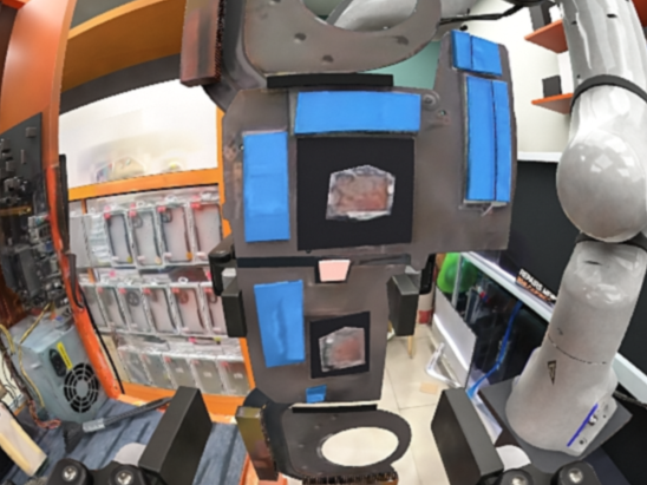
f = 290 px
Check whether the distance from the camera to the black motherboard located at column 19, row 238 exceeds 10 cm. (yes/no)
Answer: Yes.
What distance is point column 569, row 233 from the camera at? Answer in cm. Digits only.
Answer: 64.4
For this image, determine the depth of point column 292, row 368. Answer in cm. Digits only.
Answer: 12.8
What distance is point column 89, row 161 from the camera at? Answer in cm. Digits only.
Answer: 68.2
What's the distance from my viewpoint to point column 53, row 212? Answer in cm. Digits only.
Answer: 25.7
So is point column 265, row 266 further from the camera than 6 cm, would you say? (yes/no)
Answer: Yes.
